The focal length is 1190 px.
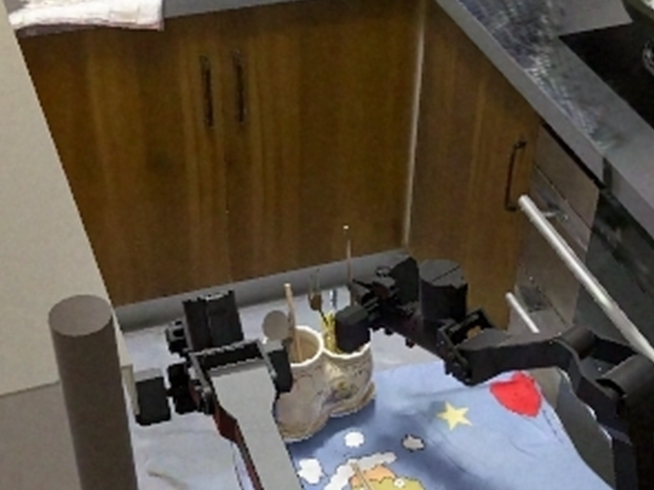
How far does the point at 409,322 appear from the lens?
1.580 metres

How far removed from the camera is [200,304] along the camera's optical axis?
4.115ft

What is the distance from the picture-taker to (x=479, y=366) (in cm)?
148.3

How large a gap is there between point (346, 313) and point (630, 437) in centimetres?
43.3

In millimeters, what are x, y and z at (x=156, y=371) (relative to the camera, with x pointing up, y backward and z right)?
(-144, -1352, -193)

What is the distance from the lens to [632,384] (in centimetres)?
129.0

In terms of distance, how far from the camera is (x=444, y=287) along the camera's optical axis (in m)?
1.500

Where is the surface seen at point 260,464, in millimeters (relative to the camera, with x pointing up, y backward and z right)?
(-208, -1123, -63)

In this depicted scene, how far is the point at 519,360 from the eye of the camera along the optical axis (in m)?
1.428

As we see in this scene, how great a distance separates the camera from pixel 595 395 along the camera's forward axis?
4.280 feet

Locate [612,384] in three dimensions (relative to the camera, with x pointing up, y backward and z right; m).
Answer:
(-0.153, -1.292, 0.313)

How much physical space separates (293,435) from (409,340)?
260 millimetres

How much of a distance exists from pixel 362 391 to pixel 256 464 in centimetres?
64.0

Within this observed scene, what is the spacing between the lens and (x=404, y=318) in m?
1.584

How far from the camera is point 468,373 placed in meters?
1.498

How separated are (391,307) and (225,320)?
1.284ft
